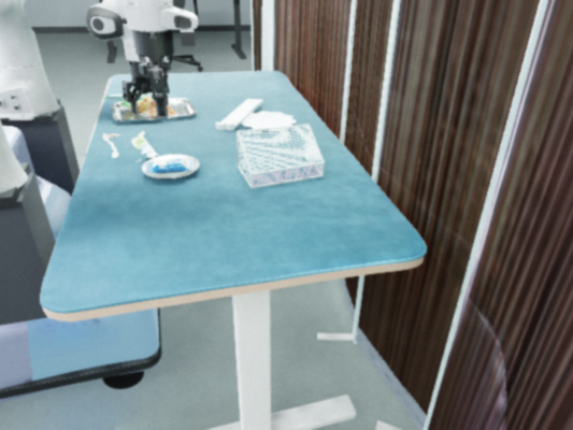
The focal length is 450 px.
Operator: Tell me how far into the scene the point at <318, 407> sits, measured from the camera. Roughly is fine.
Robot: About 4 feet
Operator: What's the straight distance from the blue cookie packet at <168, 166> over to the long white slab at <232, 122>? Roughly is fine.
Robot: About 1 foot
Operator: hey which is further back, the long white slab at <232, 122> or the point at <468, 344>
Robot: The long white slab at <232, 122>
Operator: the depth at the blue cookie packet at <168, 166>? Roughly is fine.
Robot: About 4 feet
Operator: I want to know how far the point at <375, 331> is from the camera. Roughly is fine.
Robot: About 5 feet
